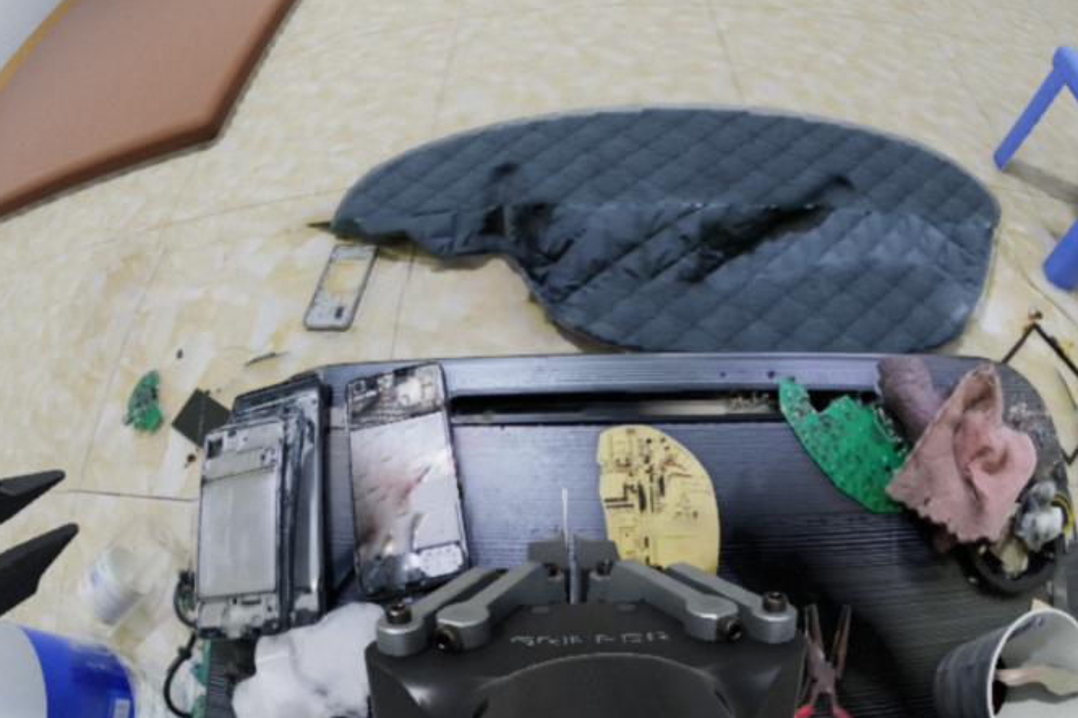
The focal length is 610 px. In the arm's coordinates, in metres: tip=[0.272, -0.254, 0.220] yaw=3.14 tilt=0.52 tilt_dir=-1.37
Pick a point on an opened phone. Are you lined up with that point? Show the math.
Opened phone: at (419, 524)
Spot straight below the gripper: (582, 583)
Offset right in the image ≈ -0.099 m
Offset up in the image ≈ 0.039 m
Image right, in the arm's axes = (cos(yaw), sin(yaw)) = (cos(3.14), sin(3.14)) = (-1.000, 0.002)
Image up, in the arm's axes = (-sin(yaw), cos(yaw)) = (-0.002, -1.000)
Move = offset right × image right + offset up × image up = -0.099 × (-1.000, 0.002) + 0.039 × (-0.002, -1.000) = (0.099, -0.039) m
Target = tip + move = (0.272, -0.254) + (0.099, -0.039) = (0.371, -0.293) m
Distance to move = √(0.099² + (-0.039)²) = 0.106 m
Lined up (within 0.02 m)? 0.106 ≥ 0.02, so no
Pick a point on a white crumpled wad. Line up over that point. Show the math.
White crumpled wad: at (328, 671)
Spot straight below the gripper: (582, 583)
Offset right in the image ≈ -0.149 m
Offset up in the image ≈ -0.055 m
Image right, in the arm's axes = (cos(yaw), sin(yaw)) = (cos(3.14), sin(3.14)) = (-1.000, 0.002)
Image up, in the arm's axes = (-sin(yaw), cos(yaw)) = (-0.002, -1.000)
Move = offset right × image right + offset up × image up = -0.149 × (-1.000, 0.002) + (-0.055) × (-0.002, -1.000) = (0.149, 0.055) m
Target = tip + move = (0.272, -0.254) + (0.149, 0.055) = (0.421, -0.199) m
Distance to move = √(0.149² + 0.055²) = 0.159 m
Lined up already (within 0.02 m)? 0.159 ≥ 0.02, so no
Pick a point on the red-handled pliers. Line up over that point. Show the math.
Red-handled pliers: at (822, 684)
Spot straight below the gripper: (582, 583)
Offset right in the image ≈ 0.138 m
Offset up in the image ≈ -0.072 m
Image right, in the arm's axes = (cos(yaw), sin(yaw)) = (cos(3.14), sin(3.14)) = (-1.000, 0.002)
Image up, in the arm's axes = (-sin(yaw), cos(yaw)) = (-0.002, -1.000)
Move = offset right × image right + offset up × image up = 0.138 × (-1.000, 0.002) + (-0.072) × (-0.002, -1.000) = (-0.138, 0.072) m
Target = tip + move = (0.272, -0.254) + (-0.138, 0.072) = (0.134, -0.182) m
Distance to move = √((-0.138)² + 0.072²) = 0.156 m
Lined up already (within 0.02 m)? 0.156 ≥ 0.02, so no
